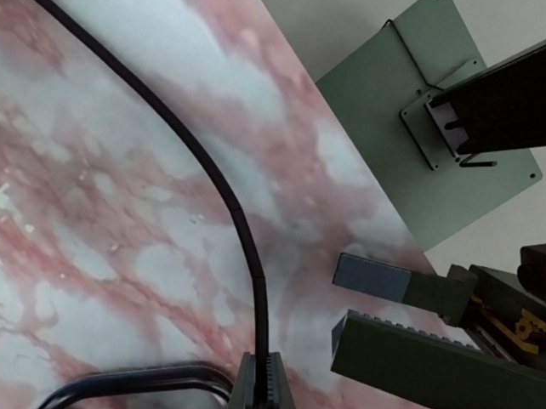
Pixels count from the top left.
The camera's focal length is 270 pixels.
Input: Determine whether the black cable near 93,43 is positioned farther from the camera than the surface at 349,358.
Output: Yes
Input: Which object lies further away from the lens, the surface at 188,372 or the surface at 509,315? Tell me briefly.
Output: The farther one is the surface at 188,372.
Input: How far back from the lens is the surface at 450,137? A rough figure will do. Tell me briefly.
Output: Roughly 65cm.
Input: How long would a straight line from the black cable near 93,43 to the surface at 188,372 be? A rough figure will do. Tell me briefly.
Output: Around 24cm, point to point.
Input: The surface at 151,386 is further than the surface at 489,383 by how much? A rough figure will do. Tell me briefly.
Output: Around 12cm deeper.
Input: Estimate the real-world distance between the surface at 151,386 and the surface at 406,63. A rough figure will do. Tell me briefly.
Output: It comes to 78cm.
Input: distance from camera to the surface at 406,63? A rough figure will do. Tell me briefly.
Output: 69cm.
